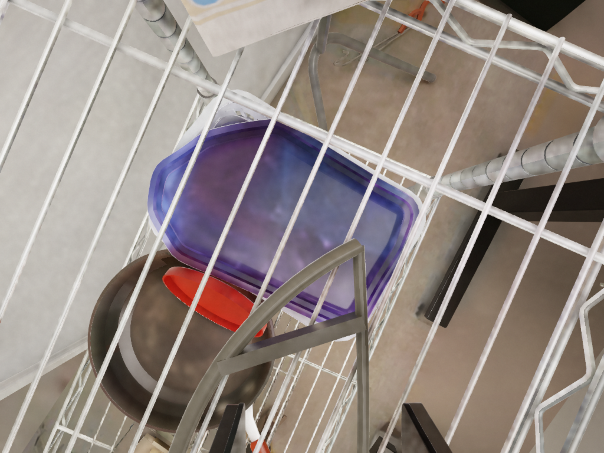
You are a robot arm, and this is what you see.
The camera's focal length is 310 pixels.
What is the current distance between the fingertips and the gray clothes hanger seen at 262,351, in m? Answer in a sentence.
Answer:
The gray clothes hanger seen at 262,351 lies roughly 0.039 metres from the fingertips.
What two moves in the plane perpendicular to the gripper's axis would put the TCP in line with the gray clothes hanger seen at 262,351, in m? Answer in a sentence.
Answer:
In the gripper's frame, pointing the fingers straight at the gray clothes hanger seen at 262,351 calls for a shift of 0.027 metres to the left and 0.019 metres up.
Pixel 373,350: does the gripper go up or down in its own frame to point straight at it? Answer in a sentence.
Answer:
For pointing at pixel 373,350, the required vertical shift in the tool frame is down.
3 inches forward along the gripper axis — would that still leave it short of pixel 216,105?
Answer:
no
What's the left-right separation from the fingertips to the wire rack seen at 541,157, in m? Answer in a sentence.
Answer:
The off-center distance of the wire rack seen at 541,157 from the gripper centerline is 0.180 metres to the right.
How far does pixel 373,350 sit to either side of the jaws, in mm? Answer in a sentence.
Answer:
The left/right displacement of pixel 373,350 relative to the tool tip is 99 millimetres to the right.
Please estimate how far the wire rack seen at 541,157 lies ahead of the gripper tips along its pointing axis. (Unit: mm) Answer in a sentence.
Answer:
Looking down the gripper's axis, the fingertips are behind the wire rack seen at 541,157 by 124 millimetres.
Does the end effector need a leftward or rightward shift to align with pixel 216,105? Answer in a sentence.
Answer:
In this image, pixel 216,105 sits on the gripper's left.
